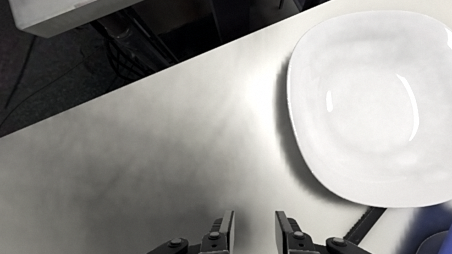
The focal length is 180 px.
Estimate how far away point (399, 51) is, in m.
0.226
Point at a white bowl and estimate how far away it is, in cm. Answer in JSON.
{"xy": [396, 115], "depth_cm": 22.4}
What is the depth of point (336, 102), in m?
0.227
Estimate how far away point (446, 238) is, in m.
0.168
